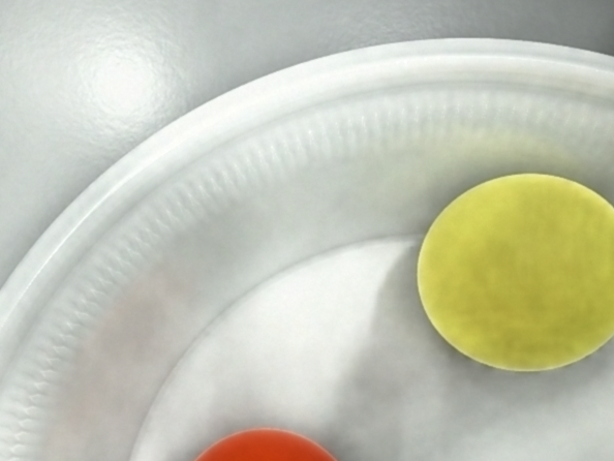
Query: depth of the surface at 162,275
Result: ~4.4 inches
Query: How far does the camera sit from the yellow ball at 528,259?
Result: ~3.7 inches
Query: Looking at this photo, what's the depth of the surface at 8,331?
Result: ~3.8 inches
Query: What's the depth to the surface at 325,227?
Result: ~4.9 inches
